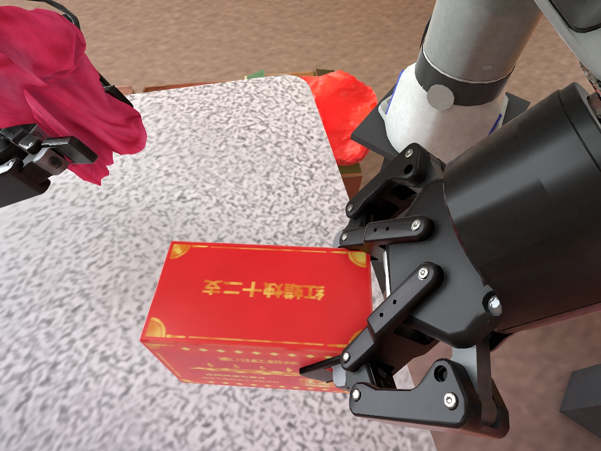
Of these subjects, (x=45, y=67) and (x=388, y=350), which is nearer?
(x=388, y=350)

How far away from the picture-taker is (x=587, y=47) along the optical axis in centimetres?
10.1

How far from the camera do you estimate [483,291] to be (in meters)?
0.143

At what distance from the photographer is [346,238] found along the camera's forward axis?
22.4cm

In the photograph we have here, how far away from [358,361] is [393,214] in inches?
3.70

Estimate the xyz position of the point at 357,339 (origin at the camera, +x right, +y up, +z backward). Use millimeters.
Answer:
(27, -54, -184)

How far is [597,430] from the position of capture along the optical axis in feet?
2.934

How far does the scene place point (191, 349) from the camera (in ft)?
0.665

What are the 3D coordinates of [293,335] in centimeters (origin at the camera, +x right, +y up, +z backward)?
(-0.3, -5.6, -19.8)

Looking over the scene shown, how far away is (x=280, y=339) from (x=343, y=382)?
0.122ft

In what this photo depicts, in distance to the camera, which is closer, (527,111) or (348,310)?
(527,111)

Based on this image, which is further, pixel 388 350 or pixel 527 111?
pixel 388 350

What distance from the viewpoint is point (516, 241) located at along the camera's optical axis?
121 mm

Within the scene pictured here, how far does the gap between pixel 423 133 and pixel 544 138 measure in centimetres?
42.8

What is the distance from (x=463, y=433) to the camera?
0.476 feet

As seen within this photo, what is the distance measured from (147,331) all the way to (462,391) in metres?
0.152

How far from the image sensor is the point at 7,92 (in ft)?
0.666
